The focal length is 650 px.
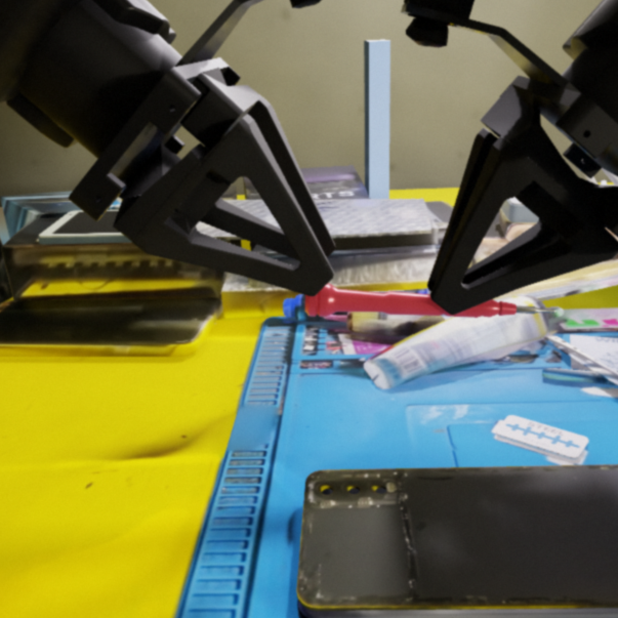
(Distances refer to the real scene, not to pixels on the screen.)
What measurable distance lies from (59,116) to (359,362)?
0.225 metres

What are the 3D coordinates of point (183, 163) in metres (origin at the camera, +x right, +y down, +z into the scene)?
(-0.047, -0.055, 0.244)

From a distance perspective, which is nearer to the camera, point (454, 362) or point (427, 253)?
point (454, 362)

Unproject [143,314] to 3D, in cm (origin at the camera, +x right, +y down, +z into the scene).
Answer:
(-12.1, 0.4, 47.6)

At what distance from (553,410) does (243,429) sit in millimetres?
165

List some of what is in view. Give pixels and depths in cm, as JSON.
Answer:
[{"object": "bubble wrap bag", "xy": [366, 222], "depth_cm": 47.7}, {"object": "red screwdriver", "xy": [344, 298], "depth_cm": 30.4}, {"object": "squeezable tube", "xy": [403, 354], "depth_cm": 38.8}, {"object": "black back cover", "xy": [595, 507], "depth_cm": 26.2}]

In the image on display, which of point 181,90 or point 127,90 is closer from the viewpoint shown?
point 181,90

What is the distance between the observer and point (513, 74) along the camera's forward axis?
2.747 ft

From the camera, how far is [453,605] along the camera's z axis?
224 millimetres

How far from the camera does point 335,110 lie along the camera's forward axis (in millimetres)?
861

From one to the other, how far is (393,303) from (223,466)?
114mm

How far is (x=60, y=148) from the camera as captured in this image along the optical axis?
0.889 metres

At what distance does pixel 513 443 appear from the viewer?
0.320 m

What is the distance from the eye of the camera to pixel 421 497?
0.273m

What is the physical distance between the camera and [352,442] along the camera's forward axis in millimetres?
329

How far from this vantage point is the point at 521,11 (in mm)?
806

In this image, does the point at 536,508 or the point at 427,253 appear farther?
the point at 427,253

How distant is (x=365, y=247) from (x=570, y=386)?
0.583 ft
